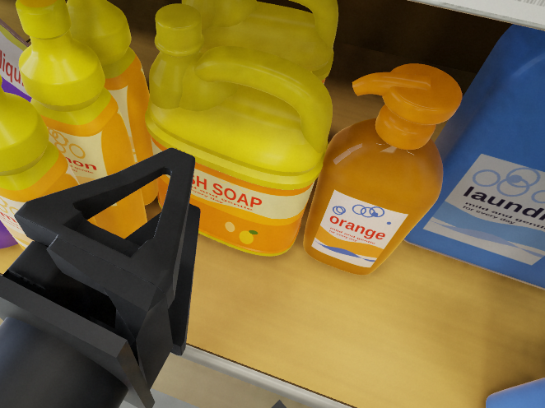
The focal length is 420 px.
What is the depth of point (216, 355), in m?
0.36
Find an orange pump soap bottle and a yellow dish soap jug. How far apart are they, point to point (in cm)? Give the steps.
Orange pump soap bottle: at (374, 219), depth: about 32.7 cm
Yellow dish soap jug: at (244, 127), depth: about 30.3 cm
Offset in the image plane: about 12.1 cm
Depth offset = 32.7 - 30.3 = 2.4 cm
Distance = sqrt(offset in the image plane^2 + depth offset^2) = sqrt(12.1^2 + 2.4^2) = 12.3 cm
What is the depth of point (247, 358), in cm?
36.0
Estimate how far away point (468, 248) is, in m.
0.40
